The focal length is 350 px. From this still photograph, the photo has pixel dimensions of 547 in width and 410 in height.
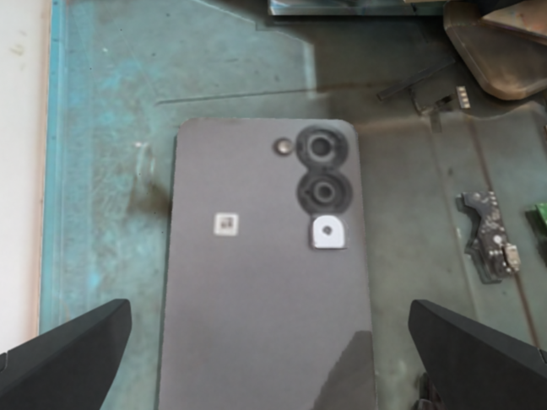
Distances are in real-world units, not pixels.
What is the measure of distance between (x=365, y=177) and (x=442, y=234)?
0.123 ft

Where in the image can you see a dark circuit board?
[491,246]

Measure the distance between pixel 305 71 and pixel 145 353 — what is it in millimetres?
130

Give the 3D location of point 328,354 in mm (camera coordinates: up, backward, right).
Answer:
(-52, -118, 19)

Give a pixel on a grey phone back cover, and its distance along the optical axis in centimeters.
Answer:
(246, 221), 13.0 centimeters

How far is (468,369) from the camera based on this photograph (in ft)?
0.267

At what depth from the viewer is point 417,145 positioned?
0.481ft

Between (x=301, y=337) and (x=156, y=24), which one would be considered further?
(x=156, y=24)

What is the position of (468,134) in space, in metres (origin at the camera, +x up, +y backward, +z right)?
(0.030, -0.149, 0.083)

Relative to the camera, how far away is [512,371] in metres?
0.069

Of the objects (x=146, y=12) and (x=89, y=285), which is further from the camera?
(x=146, y=12)

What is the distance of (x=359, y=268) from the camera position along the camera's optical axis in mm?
127

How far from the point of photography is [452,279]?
0.431 ft

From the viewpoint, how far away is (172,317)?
0.119 metres

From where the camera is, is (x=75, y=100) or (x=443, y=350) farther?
(x=75, y=100)

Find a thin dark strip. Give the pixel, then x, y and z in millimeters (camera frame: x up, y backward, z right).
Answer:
(405, 83), at (52, -152, 57)

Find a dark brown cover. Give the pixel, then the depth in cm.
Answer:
[522,67], 15.0 cm

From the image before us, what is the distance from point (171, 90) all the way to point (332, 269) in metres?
0.099

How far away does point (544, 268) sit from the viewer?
13.4cm

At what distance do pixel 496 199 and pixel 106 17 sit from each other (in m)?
0.185

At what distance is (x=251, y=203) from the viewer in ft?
0.432
